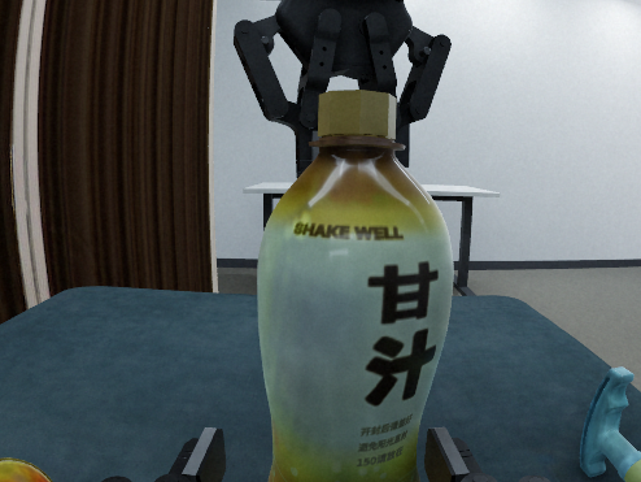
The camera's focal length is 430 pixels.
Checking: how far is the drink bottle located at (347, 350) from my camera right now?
4.8 inches
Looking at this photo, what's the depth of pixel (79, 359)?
15.0 inches
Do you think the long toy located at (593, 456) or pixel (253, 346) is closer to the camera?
the long toy located at (593, 456)
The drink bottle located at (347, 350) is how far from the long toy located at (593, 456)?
8.5 inches
